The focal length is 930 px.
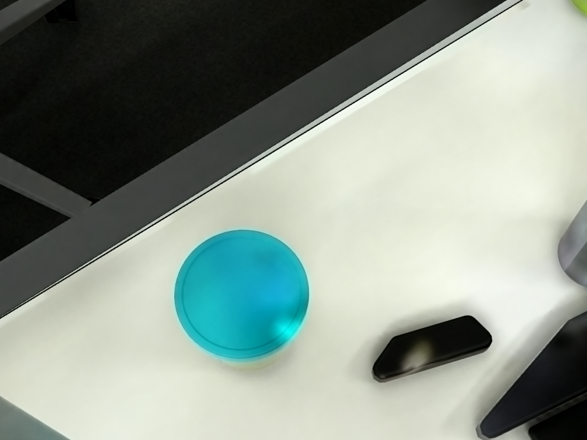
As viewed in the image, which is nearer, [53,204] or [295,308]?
[295,308]

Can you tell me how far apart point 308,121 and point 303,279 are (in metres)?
0.319

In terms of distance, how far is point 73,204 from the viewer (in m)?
1.316

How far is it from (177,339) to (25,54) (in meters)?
1.080

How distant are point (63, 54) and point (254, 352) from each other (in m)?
1.148

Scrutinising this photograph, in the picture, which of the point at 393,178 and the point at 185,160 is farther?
the point at 185,160

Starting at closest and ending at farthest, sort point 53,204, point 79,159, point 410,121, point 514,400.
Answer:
point 514,400, point 410,121, point 53,204, point 79,159

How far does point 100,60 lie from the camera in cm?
151.3

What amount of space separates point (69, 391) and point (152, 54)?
3.396 ft

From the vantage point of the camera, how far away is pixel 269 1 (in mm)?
1548

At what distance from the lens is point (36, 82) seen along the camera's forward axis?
1500 mm

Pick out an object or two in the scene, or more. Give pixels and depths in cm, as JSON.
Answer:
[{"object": "small black block", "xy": [435, 341], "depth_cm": 54.3}]

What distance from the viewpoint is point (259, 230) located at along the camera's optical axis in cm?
59.0

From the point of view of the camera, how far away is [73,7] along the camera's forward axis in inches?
58.84

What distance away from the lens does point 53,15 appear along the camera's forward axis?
1.499 meters

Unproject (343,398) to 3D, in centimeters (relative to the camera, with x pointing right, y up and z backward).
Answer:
(2.9, -10.6, -54.9)

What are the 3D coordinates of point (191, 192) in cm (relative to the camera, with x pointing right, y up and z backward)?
(-8.5, 2.3, -77.1)

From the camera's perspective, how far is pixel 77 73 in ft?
4.937
